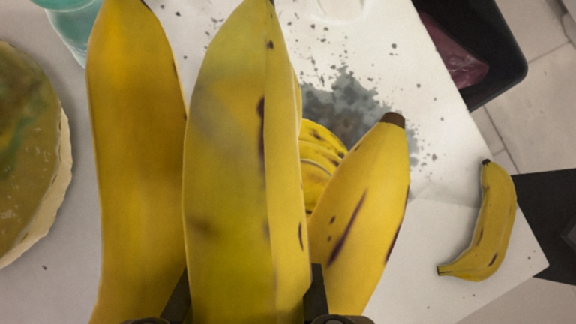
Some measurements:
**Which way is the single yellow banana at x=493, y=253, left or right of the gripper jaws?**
Right, no doubt.

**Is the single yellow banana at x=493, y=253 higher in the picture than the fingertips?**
Yes.

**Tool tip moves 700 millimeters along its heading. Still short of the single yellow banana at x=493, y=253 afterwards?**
No.

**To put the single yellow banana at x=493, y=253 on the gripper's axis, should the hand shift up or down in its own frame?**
It's down in the gripper's frame.

